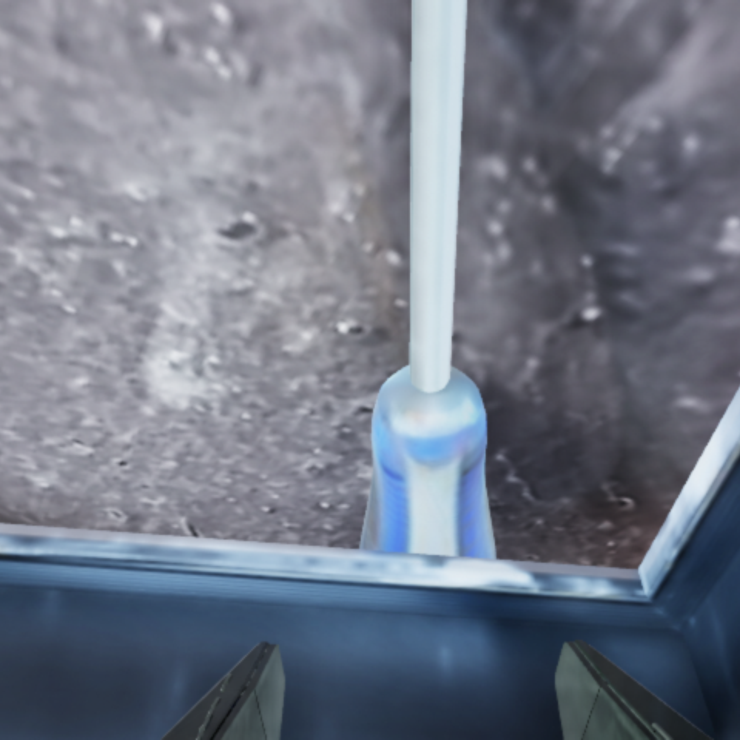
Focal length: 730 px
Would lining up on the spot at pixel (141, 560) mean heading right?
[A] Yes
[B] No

B

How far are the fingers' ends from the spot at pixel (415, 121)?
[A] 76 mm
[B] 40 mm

A

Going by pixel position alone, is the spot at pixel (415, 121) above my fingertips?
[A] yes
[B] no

A

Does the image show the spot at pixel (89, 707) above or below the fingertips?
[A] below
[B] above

A

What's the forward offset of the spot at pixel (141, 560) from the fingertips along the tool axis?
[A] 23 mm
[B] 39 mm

A

